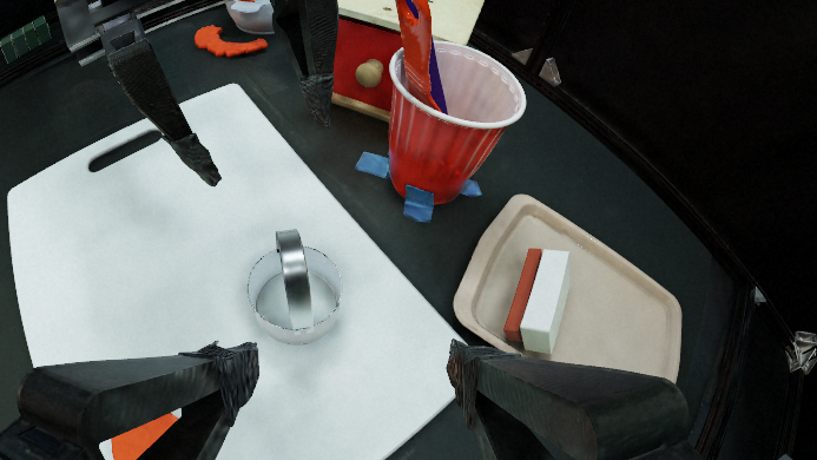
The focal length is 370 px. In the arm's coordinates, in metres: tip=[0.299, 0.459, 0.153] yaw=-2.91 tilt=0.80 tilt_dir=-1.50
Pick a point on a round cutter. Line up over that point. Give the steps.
Round cutter: pixel (291, 269)
Spot straight below the gripper: (334, 395)
Gap right in the image: about -0.027 m
Gap up in the image: about 0.048 m
Image right, in the arm's axes = (cos(yaw), sin(yaw)) = (cos(-2.91), sin(-2.91)) = (-0.973, -0.230)
Image up, in the arm's axes = (-sin(yaw), cos(yaw)) = (0.230, -0.973)
Move = gap right * image right + gap up * image up = -0.027 * (-0.973, -0.230) + 0.048 * (0.230, -0.973) = (0.037, -0.040) m
Target = tip + move = (0.299, 0.459) + (0.037, -0.040) = (0.336, 0.419) m
Distance to move = sqrt(0.037^2 + (-0.040)^2) = 0.054 m
Lined up already (within 0.02 m)? 0.054 >= 0.02, so no
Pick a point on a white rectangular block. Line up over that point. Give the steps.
White rectangular block: pixel (538, 319)
Spot straight below the gripper: (334, 395)
Gap right in the image: about 0.128 m
Gap up in the image: about 0.042 m
Image right, in the arm's axes = (cos(yaw), sin(yaw)) = (cos(-2.91), sin(-2.91)) = (-0.973, -0.230)
Image up, in the arm's axes = (-sin(yaw), cos(yaw)) = (0.230, -0.973)
Move = gap right * image right + gap up * image up = 0.128 * (-0.973, -0.230) + 0.042 * (0.230, -0.973) = (-0.115, -0.070) m
Target = tip + move = (0.299, 0.459) + (-0.115, -0.070) = (0.184, 0.389) m
Distance to move = sqrt((-0.115)^2 + (-0.070)^2) = 0.135 m
Lined up already (within 0.02 m)? 0.135 >= 0.02, so no
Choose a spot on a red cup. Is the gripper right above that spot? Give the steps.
Red cup: pixel (476, 90)
Spot straight below the gripper: (334, 395)
Gap right in the image: about 0.097 m
Gap up in the image: about 0.219 m
Image right, in the arm's axes = (cos(yaw), sin(yaw)) = (cos(-2.91), sin(-2.91)) = (-0.973, -0.230)
Image up, in the arm's axes = (-sin(yaw), cos(yaw)) = (0.230, -0.973)
Move = gap right * image right + gap up * image up = 0.097 * (-0.973, -0.230) + 0.219 * (0.230, -0.973) = (-0.044, -0.235) m
Target = tip + move = (0.299, 0.459) + (-0.044, -0.235) = (0.255, 0.224) m
Distance to move = sqrt((-0.044)^2 + (-0.235)^2) = 0.239 m
Lined up (within 0.02 m)? 0.239 >= 0.02, so no
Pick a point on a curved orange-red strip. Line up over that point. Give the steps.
Curved orange-red strip: pixel (204, 40)
Spot straight below the gripper: (334, 395)
Gap right in the image: about -0.200 m
Gap up in the image: about 0.381 m
Image right, in the arm's axes = (cos(yaw), sin(yaw)) = (cos(-2.91), sin(-2.91)) = (-0.973, -0.230)
Image up, in the arm's axes = (-sin(yaw), cos(yaw)) = (0.230, -0.973)
Move = gap right * image right + gap up * image up = -0.200 * (-0.973, -0.230) + 0.381 * (0.230, -0.973) = (0.282, -0.325) m
Target = tip + move = (0.299, 0.459) + (0.282, -0.325) = (0.581, 0.134) m
Distance to move = sqrt(0.282^2 + (-0.325)^2) = 0.430 m
Lined up already (within 0.02 m)? 0.430 >= 0.02, so no
